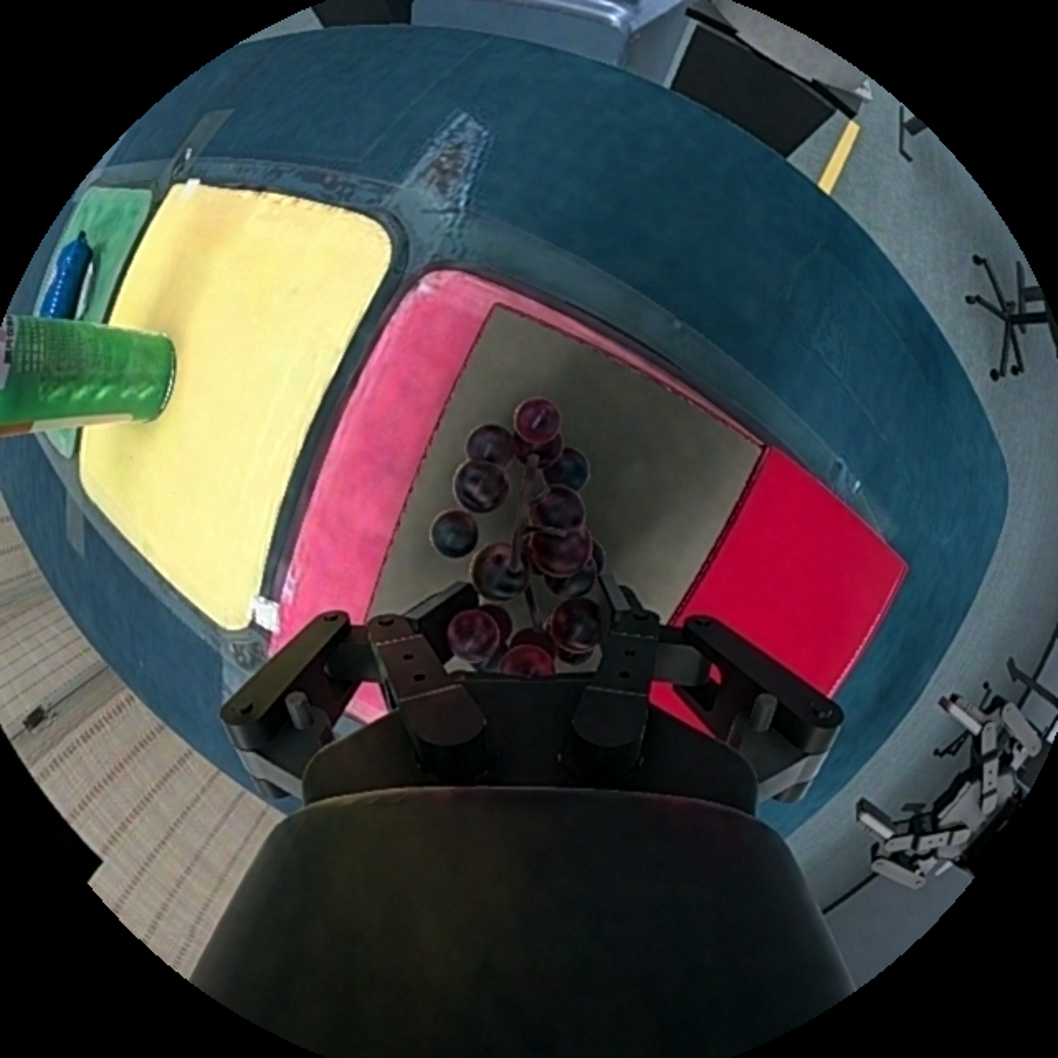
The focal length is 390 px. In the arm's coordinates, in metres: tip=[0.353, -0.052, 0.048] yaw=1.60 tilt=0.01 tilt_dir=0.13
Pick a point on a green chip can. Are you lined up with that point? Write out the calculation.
Green chip can: pixel (141, 386)
Going straight down, the gripper lands at: (533, 567)
Offset right in the image: about -0.246 m
Offset up in the image: about 0.117 m
Image right, in the arm's axes = (cos(yaw), sin(yaw)) = (cos(1.60), sin(1.60)) = (-0.029, 1.000)
Image up, in the arm's axes = (-sin(yaw), cos(yaw)) = (-1.000, -0.029)
Move = offset right * image right + offset up * image up = -0.246 * (-0.029, 1.000) + 0.117 * (-1.000, -0.029) = (-0.110, -0.249) m
Target = tip + move = (0.353, -0.052) + (-0.110, -0.249) = (0.243, -0.301) m
Distance to move = sqrt((-0.110)^2 + (-0.249)^2) = 0.272 m
Lined up (within 0.02 m)? 0.272 >= 0.02, so no
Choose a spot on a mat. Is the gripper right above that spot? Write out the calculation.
Mat: pixel (245, 271)
Going straight down, the gripper lands at: (533, 567)
Offset right in the image: about -0.178 m
Offset up in the image: about 0.181 m
Image right, in the arm's axes = (cos(yaw), sin(yaw)) = (cos(1.60), sin(1.60)) = (-0.029, 1.000)
Image up, in the arm's axes = (-sin(yaw), cos(yaw)) = (-1.000, -0.029)
Move = offset right * image right + offset up * image up = -0.178 * (-0.029, 1.000) + 0.181 * (-1.000, -0.029) = (-0.176, -0.183) m
Target = tip + move = (0.353, -0.052) + (-0.176, -0.183) = (0.177, -0.235) m
Distance to move = sqrt((-0.176)^2 + (-0.183)^2) = 0.254 m
Lined up (within 0.02 m)? 0.254 >= 0.02, so no
